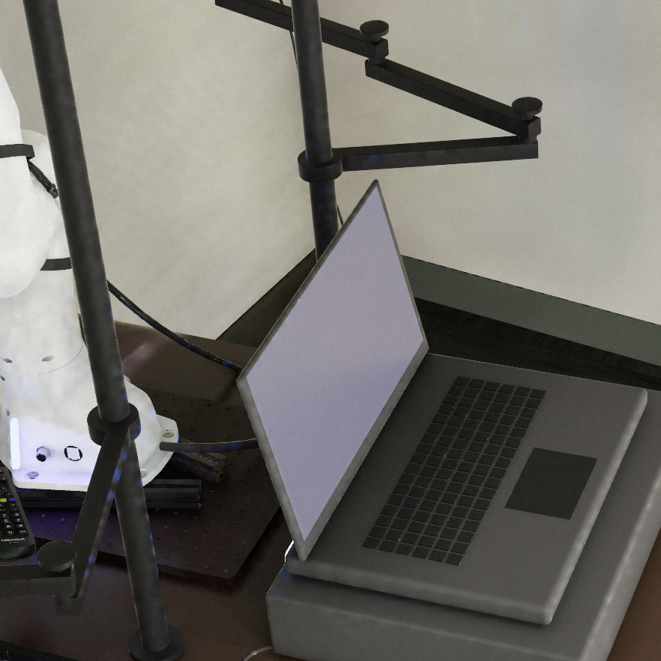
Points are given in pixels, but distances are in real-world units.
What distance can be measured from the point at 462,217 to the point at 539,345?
0.29m

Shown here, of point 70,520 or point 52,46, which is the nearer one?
point 52,46

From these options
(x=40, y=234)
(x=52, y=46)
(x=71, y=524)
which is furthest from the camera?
(x=71, y=524)

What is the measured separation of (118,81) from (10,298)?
1197 millimetres

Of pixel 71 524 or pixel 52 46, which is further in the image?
pixel 71 524

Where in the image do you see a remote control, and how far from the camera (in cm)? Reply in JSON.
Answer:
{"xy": [7, 544], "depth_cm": 240.9}

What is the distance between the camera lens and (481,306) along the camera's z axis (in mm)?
4339

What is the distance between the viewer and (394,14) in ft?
13.36

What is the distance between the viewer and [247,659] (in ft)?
8.00

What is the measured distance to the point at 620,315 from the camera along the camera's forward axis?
4155mm

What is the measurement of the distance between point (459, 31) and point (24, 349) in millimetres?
1648

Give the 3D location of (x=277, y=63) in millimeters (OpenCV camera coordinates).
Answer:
(-98, -496, 4109)

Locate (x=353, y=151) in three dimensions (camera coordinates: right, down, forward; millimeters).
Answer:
(28, -217, 2671)

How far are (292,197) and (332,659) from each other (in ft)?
6.46

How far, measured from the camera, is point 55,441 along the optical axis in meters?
2.63

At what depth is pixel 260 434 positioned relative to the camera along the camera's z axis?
2300 mm

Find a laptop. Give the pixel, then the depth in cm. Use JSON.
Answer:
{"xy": [401, 514], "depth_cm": 243.5}

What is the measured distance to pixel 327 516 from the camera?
2432mm

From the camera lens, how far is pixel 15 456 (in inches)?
104.58
